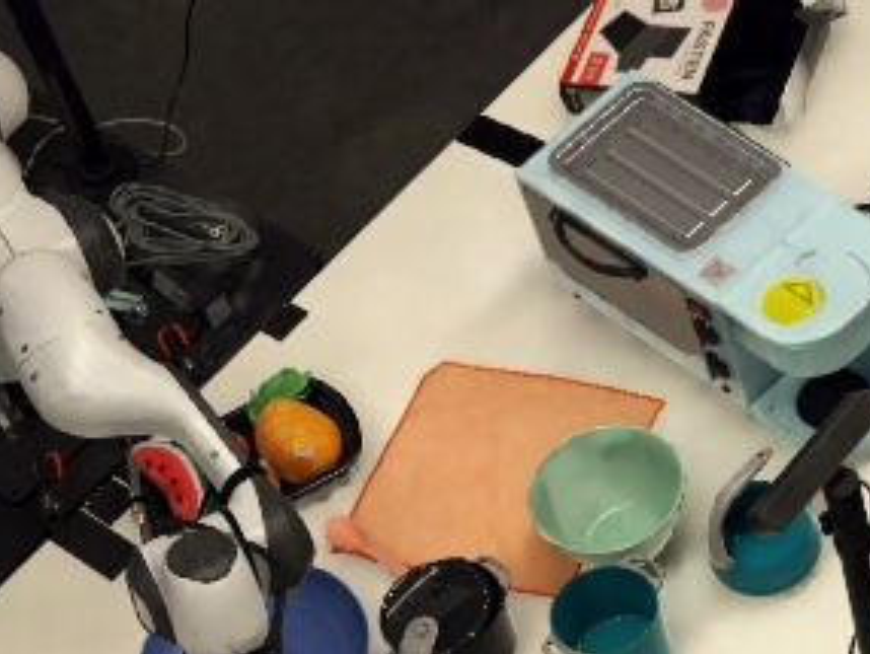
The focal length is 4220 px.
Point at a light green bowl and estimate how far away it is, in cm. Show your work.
Pixel: (600, 485)
Opposite edges: (527, 497), (684, 497)
Span in the image = 684 - 527 = 157 px
True span ~ 16.2 cm
Depth = focal length * true span / span in the image = 4220 * 16.2 / 157 = 435.4 cm
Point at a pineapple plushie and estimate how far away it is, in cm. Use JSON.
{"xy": [278, 409], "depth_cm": 450.2}
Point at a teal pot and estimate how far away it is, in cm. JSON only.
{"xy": [612, 606], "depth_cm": 432.6}
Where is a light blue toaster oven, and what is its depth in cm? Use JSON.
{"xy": [804, 253], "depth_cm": 430.4}
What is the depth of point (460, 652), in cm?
426.1
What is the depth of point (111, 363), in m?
4.102
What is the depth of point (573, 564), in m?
4.393
